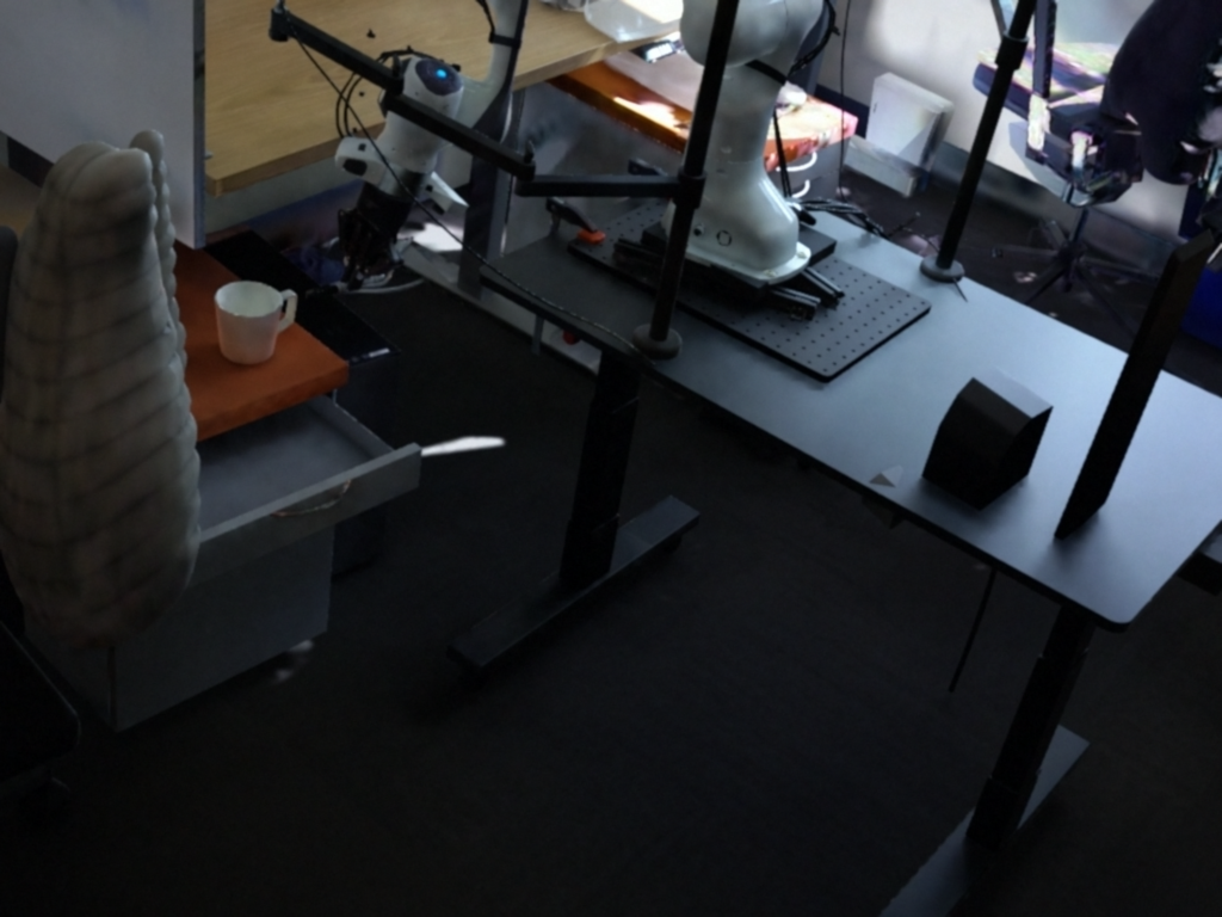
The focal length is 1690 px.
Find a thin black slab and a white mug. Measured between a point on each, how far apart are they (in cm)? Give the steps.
Thin black slab: pixel (1158, 326), depth ≈ 188.5 cm
White mug: pixel (252, 309), depth ≈ 246.0 cm
Offset in the image plane ≈ 113.4 cm
Depth offset = 246.0 - 188.5 = 57.5 cm
Total distance = sqrt(offset in the image plane^2 + depth offset^2) = sqrt(113.4^2 + 57.5^2) = 127.1 cm
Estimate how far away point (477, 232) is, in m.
3.618
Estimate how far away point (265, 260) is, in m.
2.887
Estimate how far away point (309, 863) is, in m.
2.444
